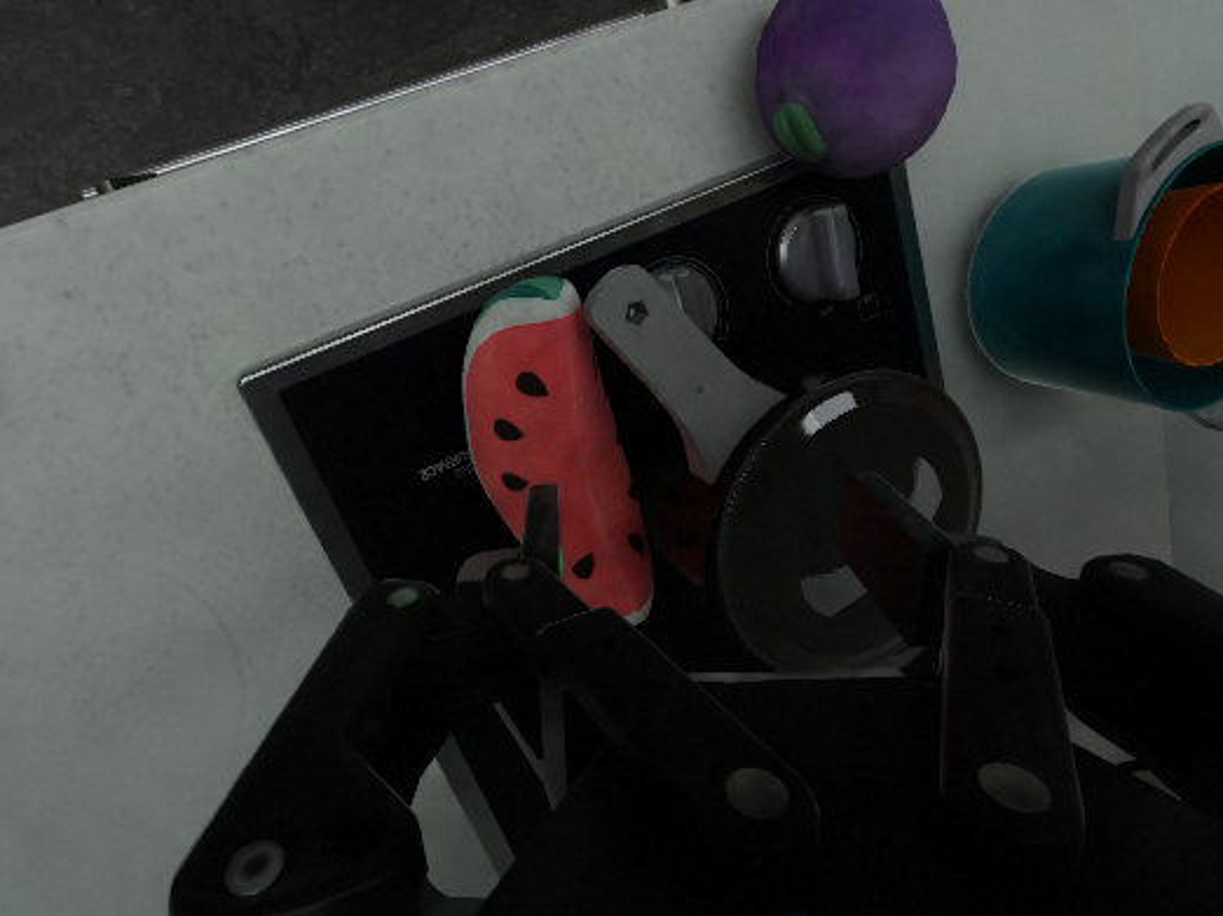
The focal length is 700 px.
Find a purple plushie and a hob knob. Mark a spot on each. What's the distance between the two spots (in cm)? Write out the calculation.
Purple plushie: pixel (837, 48), depth: about 24.4 cm
Hob knob: pixel (807, 258), depth: about 30.5 cm
Gap across the image: about 6.2 cm
Depth gap = 30.5 - 24.4 = 6.1 cm
Total distance = sqrt(gap across the image^2 + depth gap^2) = sqrt(6.2^2 + 6.1^2) = 8.7 cm
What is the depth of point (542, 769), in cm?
10.7
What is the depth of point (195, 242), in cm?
23.5
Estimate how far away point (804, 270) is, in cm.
30.6
